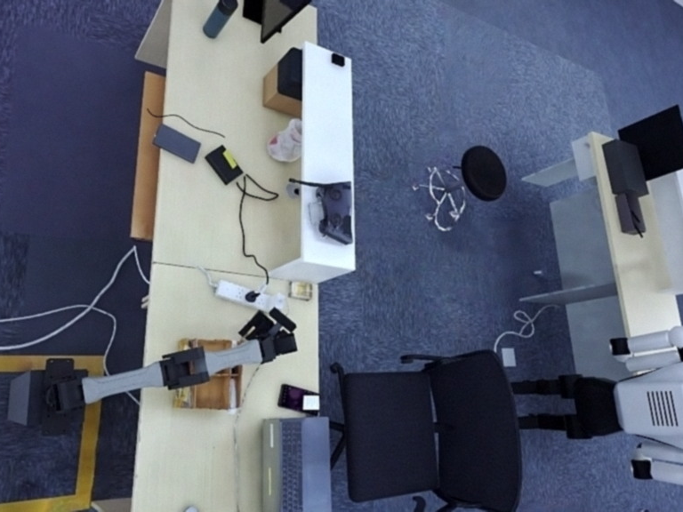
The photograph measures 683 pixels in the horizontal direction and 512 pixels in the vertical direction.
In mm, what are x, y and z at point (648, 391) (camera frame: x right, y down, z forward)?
(1304, 577, 2399)

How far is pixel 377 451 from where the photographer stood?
7.543ft

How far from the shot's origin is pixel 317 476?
1796mm

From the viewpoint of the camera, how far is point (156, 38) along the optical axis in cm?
242.8

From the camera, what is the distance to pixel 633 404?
2.444m

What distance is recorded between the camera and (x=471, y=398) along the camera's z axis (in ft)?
8.147

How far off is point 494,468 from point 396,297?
1.098m

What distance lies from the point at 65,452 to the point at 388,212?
2103mm

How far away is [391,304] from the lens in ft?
10.295

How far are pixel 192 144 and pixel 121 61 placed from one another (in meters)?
1.047

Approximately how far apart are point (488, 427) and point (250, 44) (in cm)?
188.0

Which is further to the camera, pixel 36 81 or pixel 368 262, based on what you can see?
pixel 368 262

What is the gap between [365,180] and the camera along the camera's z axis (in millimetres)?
3246

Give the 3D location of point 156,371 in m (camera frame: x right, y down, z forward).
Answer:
(-0.468, 0.291, 1.345)

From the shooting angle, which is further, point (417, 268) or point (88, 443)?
point (417, 268)

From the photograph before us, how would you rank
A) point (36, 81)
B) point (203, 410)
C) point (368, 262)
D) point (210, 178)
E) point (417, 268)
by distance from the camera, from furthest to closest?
point (417, 268) > point (368, 262) > point (36, 81) > point (210, 178) > point (203, 410)

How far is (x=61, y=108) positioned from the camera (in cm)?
231.1
